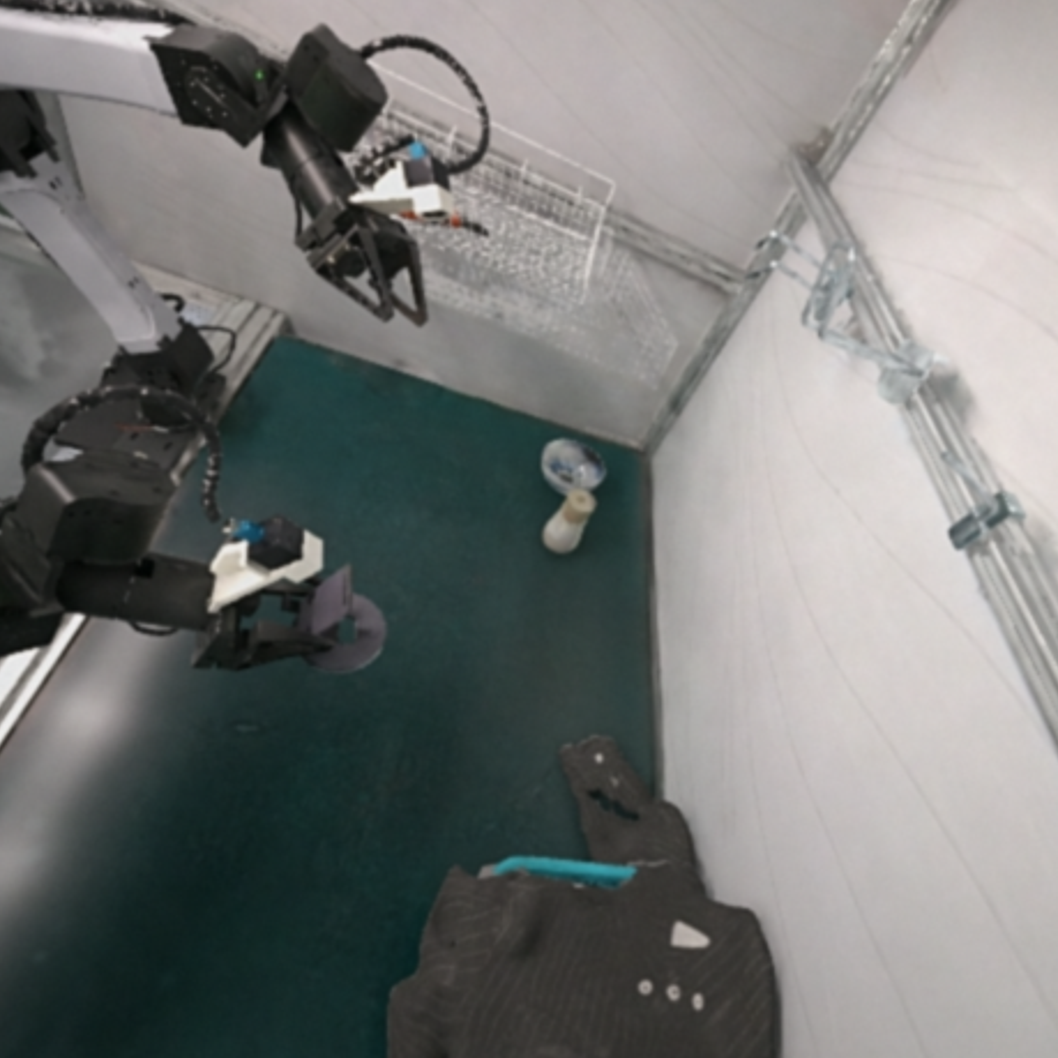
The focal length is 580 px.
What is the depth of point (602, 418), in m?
1.225
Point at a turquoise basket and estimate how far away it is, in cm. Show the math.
Pixel: (556, 870)
Endpoints: (500, 863), (629, 878)
Size in the image = √((629 − 500)² + (878 − 863)²) = 130 px
Physical size ≈ 14.3 cm
Distance from the camera = focal length × physical size ÷ size in the image = 580 × 14.3 ÷ 130 = 63.8 cm
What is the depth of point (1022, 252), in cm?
49.5
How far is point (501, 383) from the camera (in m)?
1.161
